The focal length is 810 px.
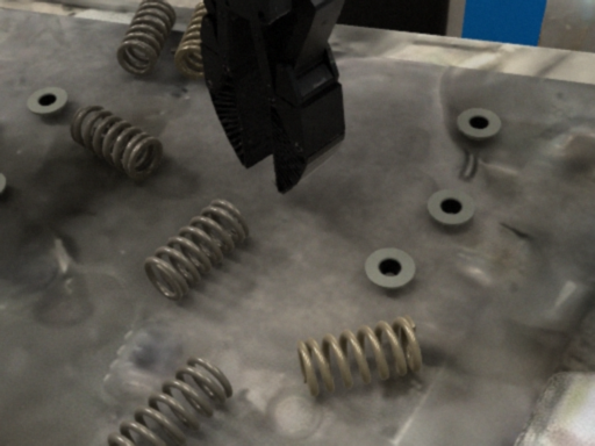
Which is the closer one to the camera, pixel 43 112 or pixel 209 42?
pixel 209 42

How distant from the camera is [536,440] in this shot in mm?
332

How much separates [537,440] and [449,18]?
0.693 meters

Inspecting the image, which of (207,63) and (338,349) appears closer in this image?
(338,349)

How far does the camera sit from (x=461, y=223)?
0.422 m

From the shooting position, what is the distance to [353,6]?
0.949 meters

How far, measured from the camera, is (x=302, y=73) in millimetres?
365

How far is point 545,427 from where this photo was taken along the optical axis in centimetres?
33.5

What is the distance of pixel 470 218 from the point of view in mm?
424

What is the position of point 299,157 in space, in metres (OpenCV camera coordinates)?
(0.001, -0.032, 0.393)

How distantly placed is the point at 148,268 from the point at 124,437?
0.315 feet

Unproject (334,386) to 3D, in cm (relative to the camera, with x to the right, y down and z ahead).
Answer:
(1.6, 7.2, 35.8)

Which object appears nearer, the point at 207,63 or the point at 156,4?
the point at 207,63

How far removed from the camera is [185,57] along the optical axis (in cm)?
52.5

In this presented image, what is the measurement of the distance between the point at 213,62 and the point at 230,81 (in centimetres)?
1.3

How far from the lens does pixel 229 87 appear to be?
41.4cm

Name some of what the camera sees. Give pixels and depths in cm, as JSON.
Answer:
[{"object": "metal coil spring", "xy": [156, 415], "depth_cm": 33.9}, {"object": "grey spring retainer", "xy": [445, 200], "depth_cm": 43.4}]

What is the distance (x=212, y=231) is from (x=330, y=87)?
0.106m
